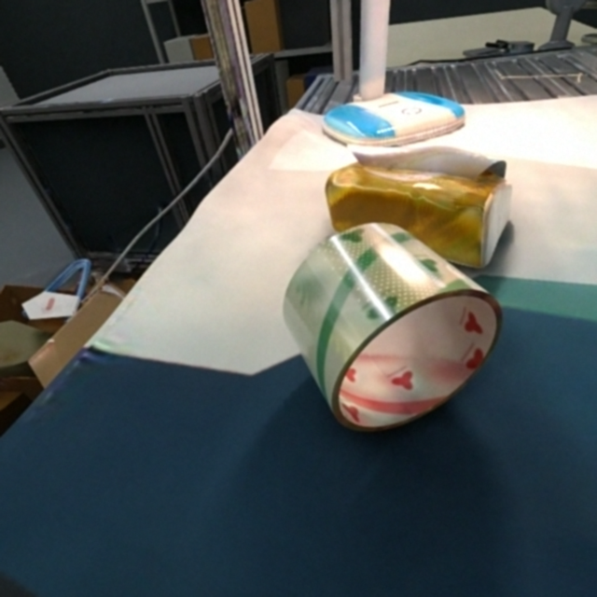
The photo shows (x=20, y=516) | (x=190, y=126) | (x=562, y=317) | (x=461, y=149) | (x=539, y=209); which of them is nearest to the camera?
(x=20, y=516)

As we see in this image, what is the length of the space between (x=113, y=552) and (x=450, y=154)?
31.2 cm

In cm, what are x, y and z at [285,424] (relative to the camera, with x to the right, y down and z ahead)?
(-0.7, 6.8, 20.1)

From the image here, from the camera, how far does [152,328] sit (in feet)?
0.896

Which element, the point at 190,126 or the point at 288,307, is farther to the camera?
the point at 190,126

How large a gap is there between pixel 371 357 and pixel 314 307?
0.074m

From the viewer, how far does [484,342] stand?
0.596 feet

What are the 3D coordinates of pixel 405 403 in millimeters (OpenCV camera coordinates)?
(56, 55, 197)

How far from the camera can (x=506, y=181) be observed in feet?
0.983

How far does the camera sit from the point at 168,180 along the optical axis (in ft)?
4.085

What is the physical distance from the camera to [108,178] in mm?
1348

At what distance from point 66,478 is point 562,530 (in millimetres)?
229

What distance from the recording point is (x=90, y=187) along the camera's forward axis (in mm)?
1396

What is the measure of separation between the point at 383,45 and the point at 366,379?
51.6 cm

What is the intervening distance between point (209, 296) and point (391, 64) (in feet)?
3.383

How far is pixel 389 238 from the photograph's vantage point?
0.572 ft

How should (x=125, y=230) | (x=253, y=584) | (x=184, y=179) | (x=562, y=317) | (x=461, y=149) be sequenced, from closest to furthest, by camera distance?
1. (x=253, y=584)
2. (x=562, y=317)
3. (x=461, y=149)
4. (x=184, y=179)
5. (x=125, y=230)

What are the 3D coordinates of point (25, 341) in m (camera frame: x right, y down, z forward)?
(-0.767, 0.122, 1.057)

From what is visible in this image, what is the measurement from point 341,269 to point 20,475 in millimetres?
198

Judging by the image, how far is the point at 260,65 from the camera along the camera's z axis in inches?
56.65

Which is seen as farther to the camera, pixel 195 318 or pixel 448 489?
pixel 195 318

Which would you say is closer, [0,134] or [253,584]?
[253,584]

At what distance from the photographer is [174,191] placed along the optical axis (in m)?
1.268
